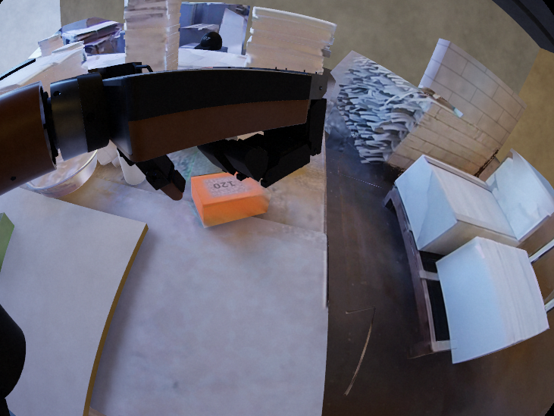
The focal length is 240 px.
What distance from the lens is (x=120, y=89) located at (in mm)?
65

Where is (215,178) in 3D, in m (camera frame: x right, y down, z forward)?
(-0.084, -0.040, 0.312)

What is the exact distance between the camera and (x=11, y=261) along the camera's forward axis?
16.5 centimetres

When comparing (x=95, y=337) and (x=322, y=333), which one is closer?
(x=95, y=337)

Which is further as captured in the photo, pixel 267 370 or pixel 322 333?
pixel 322 333

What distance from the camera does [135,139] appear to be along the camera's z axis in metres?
0.074

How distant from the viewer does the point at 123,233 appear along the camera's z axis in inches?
9.77

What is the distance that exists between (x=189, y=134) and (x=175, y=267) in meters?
0.206

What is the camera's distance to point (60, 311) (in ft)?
0.533

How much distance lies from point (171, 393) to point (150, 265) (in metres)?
0.147

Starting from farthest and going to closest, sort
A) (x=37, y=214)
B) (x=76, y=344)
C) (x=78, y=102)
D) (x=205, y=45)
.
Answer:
(x=205, y=45) → (x=37, y=214) → (x=76, y=344) → (x=78, y=102)

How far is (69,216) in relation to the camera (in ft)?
0.786

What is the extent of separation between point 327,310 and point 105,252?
27.3cm

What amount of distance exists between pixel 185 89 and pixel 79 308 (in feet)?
0.831

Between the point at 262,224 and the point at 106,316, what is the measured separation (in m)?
0.227

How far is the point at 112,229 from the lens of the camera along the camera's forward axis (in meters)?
0.248

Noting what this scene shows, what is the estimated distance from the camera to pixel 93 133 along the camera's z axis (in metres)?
0.088

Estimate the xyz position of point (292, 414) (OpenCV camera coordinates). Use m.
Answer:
(0.017, 0.203, 0.168)

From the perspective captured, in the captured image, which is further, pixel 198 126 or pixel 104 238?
pixel 104 238

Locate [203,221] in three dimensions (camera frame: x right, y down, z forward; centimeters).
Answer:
(-9.3, 1.7, 28.6)

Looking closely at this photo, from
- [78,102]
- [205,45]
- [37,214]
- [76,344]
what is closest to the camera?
[78,102]

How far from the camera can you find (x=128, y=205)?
0.291 meters

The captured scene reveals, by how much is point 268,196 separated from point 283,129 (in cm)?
13.3
